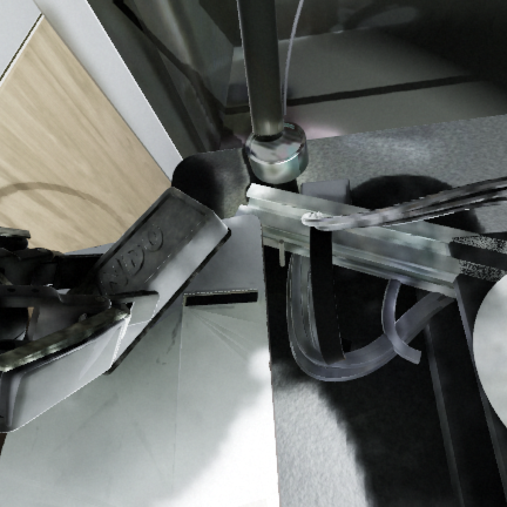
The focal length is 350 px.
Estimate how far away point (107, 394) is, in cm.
25.3
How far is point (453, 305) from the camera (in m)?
0.284
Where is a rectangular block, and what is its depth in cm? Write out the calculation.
Position in the image: (166, 250)
Edges: (110, 246), (170, 304)
Size in the image = sqrt((170 - 110)^2 + (304 - 246)^2) = 83 px
Real size ≈ 5.8 cm
Depth = focal length * real size / size in the image = 350 * 5.8 / 83 = 24.5 cm
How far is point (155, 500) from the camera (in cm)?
21.4
